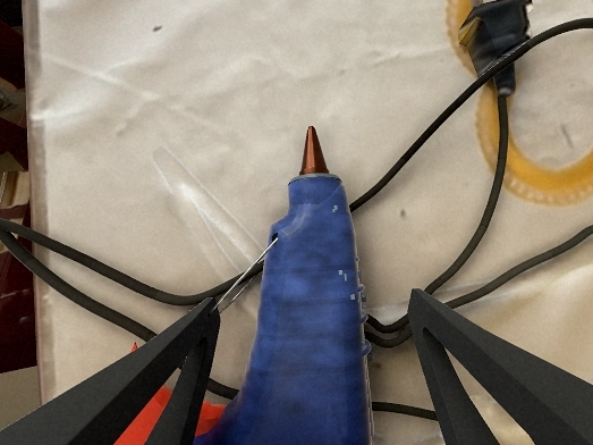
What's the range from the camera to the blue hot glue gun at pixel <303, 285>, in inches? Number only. 4
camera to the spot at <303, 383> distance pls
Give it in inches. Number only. 4
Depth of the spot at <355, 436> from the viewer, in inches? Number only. 4
